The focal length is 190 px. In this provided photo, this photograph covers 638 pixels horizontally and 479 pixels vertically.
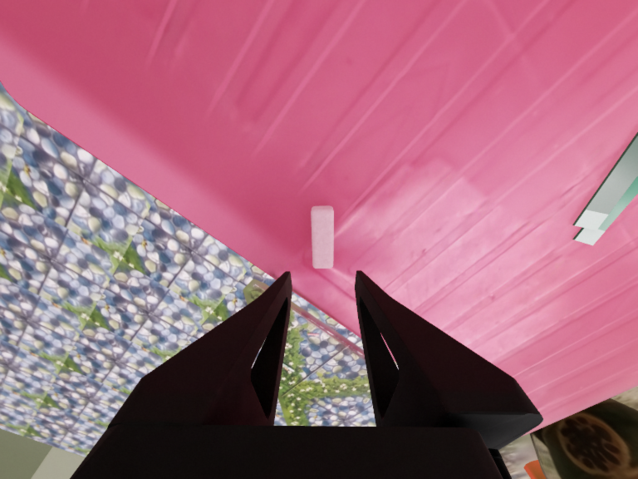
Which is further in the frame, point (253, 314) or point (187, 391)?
point (253, 314)

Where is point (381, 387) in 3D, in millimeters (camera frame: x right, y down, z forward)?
(26, 62, 82)

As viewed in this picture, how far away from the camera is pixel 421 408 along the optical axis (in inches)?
1.76

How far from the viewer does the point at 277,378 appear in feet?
0.280

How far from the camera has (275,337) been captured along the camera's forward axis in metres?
0.094

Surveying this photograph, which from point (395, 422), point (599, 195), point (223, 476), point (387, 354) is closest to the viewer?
point (223, 476)

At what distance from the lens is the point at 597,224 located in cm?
15.2

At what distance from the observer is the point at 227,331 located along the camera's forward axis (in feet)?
0.192

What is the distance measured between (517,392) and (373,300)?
44 mm

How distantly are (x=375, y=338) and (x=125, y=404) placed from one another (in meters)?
0.087

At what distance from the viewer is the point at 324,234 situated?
0.482 feet

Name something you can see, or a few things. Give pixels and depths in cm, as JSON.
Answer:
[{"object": "pale pink block", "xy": [323, 224], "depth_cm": 14.4}, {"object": "green strip", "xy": [587, 235], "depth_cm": 15.8}]

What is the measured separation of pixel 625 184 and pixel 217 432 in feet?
0.899

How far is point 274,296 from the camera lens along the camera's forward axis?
81 mm

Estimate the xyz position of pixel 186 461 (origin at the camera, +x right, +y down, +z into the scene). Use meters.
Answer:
(-0.022, 0.037, 0.032)

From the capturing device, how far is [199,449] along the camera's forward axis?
3.3 centimetres

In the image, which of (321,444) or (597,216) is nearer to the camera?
(321,444)
